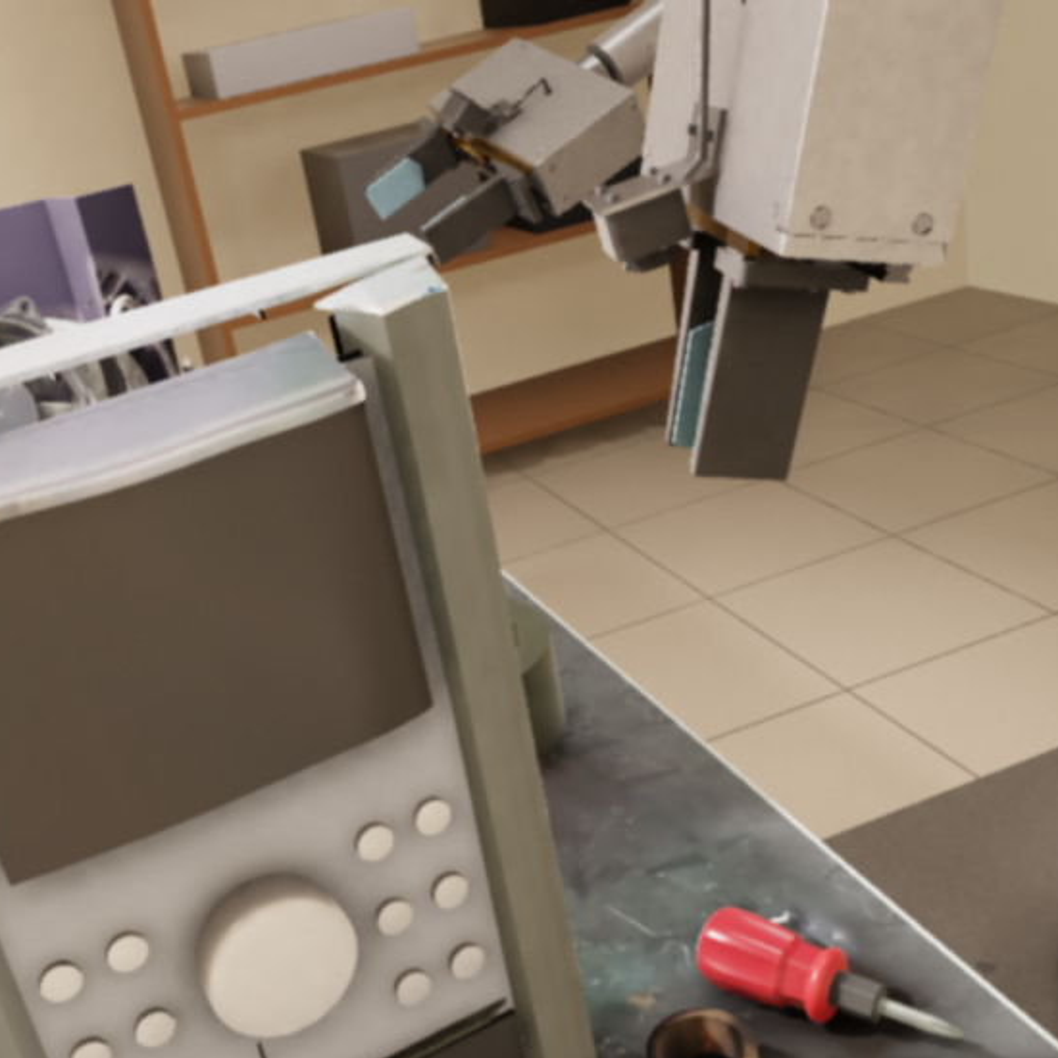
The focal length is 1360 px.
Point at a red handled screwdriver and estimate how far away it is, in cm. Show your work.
Pixel: (783, 964)
Edge pixels: (817, 1021), (844, 956)
Span in the image = sqrt((844 - 817)**2 + (1021 - 956)**2) = 70 px
Real span ~ 2.5 cm
Depth = focal length * real span / span in the image = 1360 * 2.5 / 70 = 48.6 cm
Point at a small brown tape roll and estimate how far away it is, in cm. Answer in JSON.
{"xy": [710, 1037], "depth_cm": 48.2}
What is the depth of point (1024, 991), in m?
0.89
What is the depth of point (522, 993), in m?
0.41
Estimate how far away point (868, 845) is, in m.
1.05
